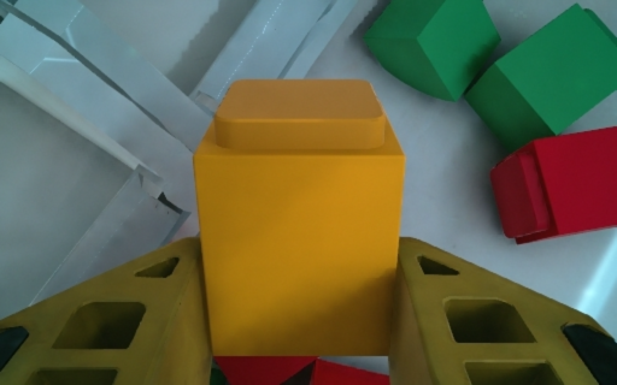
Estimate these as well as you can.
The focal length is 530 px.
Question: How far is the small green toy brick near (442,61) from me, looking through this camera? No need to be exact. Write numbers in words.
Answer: nineteen centimetres

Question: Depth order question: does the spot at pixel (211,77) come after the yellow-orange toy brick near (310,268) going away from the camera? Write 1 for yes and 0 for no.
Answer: 1

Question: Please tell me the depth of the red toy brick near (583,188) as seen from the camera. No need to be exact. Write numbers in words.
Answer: seventeen centimetres

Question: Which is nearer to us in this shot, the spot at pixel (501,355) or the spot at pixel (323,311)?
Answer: the spot at pixel (501,355)

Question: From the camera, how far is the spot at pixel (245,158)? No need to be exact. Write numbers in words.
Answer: eight centimetres

